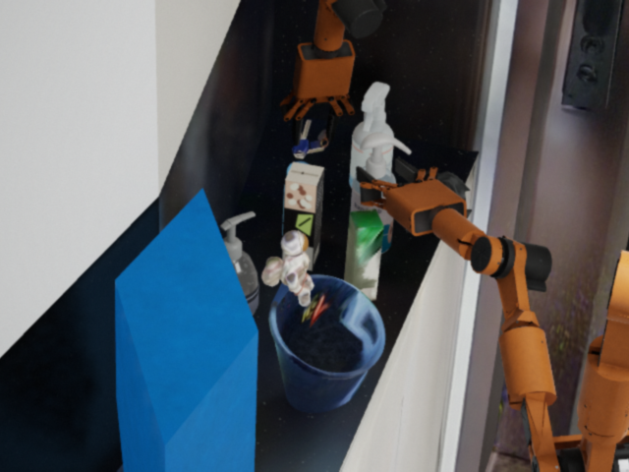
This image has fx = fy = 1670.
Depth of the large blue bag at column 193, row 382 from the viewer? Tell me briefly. Somewhere near 176 centimeters.
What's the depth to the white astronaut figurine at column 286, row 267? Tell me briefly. Roughly 217 centimeters from the viewpoint.
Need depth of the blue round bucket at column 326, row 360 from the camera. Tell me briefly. 226 centimeters.
